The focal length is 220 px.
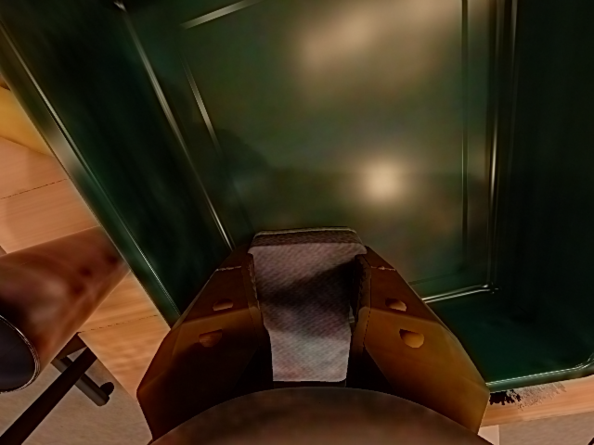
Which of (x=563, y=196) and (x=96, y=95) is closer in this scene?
(x=96, y=95)

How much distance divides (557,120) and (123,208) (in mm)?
249

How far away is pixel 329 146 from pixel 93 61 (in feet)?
0.465

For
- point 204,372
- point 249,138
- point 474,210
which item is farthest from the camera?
point 474,210

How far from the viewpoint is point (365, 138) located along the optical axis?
0.165 meters

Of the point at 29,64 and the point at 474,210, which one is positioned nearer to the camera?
the point at 29,64

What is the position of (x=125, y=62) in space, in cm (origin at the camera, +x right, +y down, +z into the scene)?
(-10.6, -9.9, 13.8)

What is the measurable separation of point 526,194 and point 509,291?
0.314ft

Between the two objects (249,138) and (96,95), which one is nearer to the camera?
(96,95)

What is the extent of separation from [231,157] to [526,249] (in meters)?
0.241

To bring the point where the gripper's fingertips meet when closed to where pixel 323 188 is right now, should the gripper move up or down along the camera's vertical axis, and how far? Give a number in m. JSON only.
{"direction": "up", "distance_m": 0.051}

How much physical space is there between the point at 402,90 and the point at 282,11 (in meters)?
0.092

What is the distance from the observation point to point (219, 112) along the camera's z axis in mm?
159

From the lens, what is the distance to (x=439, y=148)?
0.168m

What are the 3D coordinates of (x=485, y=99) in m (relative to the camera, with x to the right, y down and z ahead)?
(0.132, -0.086, 0.156)

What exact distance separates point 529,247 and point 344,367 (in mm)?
168

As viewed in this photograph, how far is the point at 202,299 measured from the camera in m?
0.081

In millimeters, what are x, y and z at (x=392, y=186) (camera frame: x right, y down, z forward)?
(76, -29, 179)

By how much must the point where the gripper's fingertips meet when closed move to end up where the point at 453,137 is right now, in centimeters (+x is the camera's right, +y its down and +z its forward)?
(11.1, -8.6, 1.3)

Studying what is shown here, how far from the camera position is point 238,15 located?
5.45 inches

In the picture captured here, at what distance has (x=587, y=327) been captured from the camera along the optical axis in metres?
0.147

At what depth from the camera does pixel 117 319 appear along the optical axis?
0.237m

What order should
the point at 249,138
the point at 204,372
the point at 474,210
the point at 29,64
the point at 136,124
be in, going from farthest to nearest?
the point at 474,210, the point at 249,138, the point at 136,124, the point at 29,64, the point at 204,372

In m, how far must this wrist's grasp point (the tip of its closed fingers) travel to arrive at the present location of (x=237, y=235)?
0.073

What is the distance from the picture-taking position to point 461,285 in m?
0.216

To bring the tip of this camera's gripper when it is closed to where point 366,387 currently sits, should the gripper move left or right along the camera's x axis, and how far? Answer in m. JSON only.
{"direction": "right", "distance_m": 0.017}

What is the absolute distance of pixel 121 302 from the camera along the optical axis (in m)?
0.229
